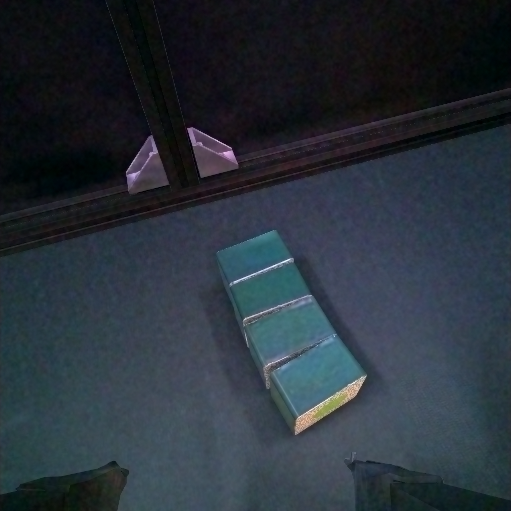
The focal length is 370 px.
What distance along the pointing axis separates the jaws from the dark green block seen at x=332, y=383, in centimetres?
Roughly 4.9 cm ahead of the tips.
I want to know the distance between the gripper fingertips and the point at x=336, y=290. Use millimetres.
It's 134 mm.
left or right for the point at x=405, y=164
Looks like right.
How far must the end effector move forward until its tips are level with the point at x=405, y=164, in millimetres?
177 mm from the fingertips.
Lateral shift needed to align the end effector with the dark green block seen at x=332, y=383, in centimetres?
Probably 3.8 cm to the right.
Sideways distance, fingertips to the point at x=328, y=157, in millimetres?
58 mm to the right, roughly.
